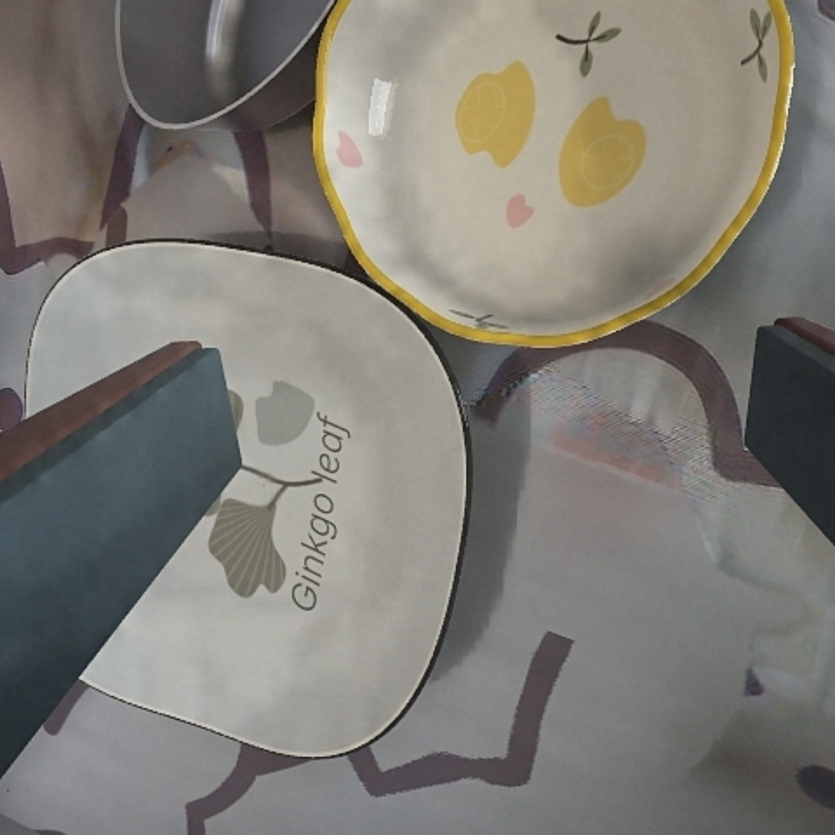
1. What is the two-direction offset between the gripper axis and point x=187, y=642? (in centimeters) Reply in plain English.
Relative to where the gripper currently aims, point x=187, y=642 lies 12.8 cm left and 15.8 cm down.
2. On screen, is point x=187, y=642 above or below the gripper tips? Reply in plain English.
Point x=187, y=642 appears below the gripper tips in the 2D image.
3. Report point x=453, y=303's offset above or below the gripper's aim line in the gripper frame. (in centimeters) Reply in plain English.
The up/down move of the end effector in its own frame that lines it up with point x=453, y=303 is 1.5 cm down.
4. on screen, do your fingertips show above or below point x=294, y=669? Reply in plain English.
The fingertips appear above point x=294, y=669 in the photo.
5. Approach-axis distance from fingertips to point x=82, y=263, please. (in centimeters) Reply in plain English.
Ignoring sideways offset, point x=82, y=263 is ahead of the fingertips along the tool axis by 14.4 cm.
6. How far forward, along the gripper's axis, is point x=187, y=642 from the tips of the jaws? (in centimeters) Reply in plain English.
The axial distance from the jaws to point x=187, y=642 is 11.6 cm.
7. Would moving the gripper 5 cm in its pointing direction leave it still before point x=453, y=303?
Yes.
